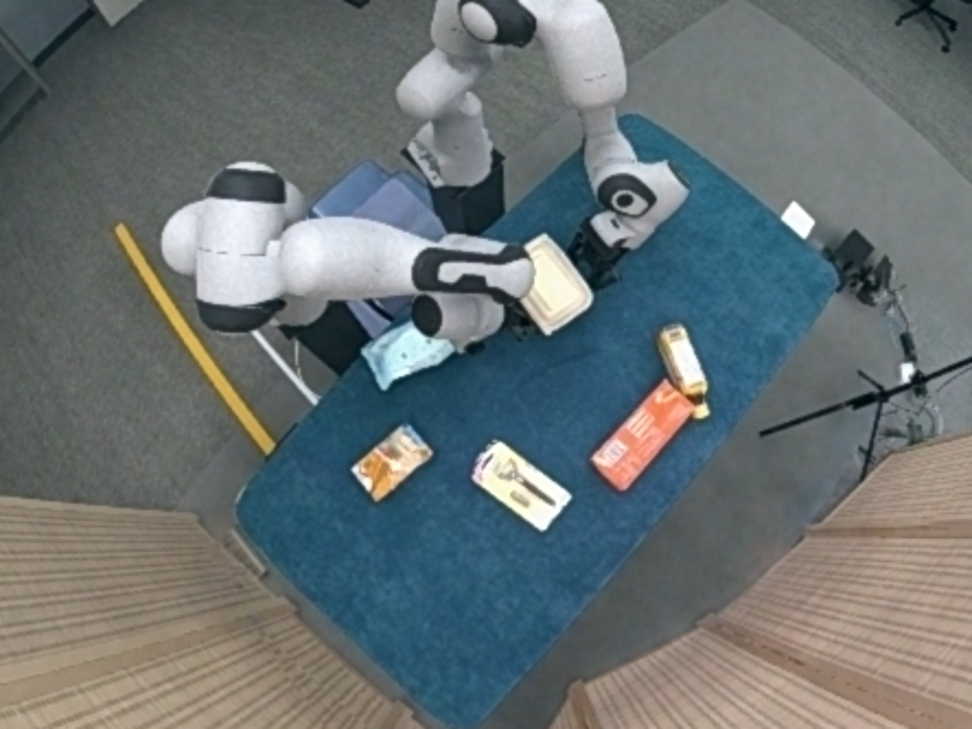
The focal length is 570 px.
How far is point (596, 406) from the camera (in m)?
1.205
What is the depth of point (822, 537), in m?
1.794
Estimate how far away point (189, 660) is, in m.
1.034
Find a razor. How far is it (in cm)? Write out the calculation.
Location: (550, 498)
Edge pixels: (479, 456), (556, 514)
Size in pixels = sqrt((556 - 479)^2 + (514 - 456)^2) = 96 px
Actual size: about 19.6 cm
Distance = focal length * actual size / size in pixels = 570 * 19.6 / 96 = 116.4 cm
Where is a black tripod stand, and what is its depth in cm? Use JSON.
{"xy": [883, 397], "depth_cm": 157.9}
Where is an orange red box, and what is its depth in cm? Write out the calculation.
Location: (627, 449)
Edge pixels: (604, 476), (680, 394)
Size in pixels = sqrt((680 - 604)^2 + (476 - 394)^2) = 112 px
Actual size: about 23.4 cm
Distance = focal length * actual size / size in pixels = 570 * 23.4 / 112 = 119.1 cm
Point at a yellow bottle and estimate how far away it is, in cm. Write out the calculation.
Location: (686, 377)
Edge pixels: (667, 326), (698, 406)
Size in pixels = sqrt((698 - 667)^2 + (406 - 326)^2) = 86 px
Actual size: about 17.9 cm
Distance = focal length * actual size / size in pixels = 570 * 17.9 / 86 = 118.6 cm
